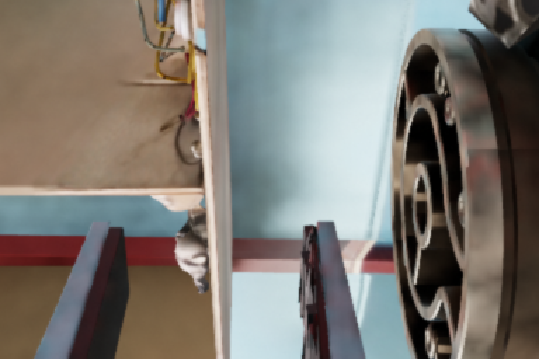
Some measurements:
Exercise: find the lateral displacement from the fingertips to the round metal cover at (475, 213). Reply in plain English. Close to 0.067 m right.
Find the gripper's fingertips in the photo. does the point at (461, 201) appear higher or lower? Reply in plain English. The point at (461, 201) is higher in the photo.
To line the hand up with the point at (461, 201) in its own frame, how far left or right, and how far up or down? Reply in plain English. Move the gripper 0.068 m right and 0.015 m down.
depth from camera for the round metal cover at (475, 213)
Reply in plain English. Roughly 0.201 m from the viewpoint.
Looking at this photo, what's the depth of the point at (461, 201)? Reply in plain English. Maybe 0.219 m.
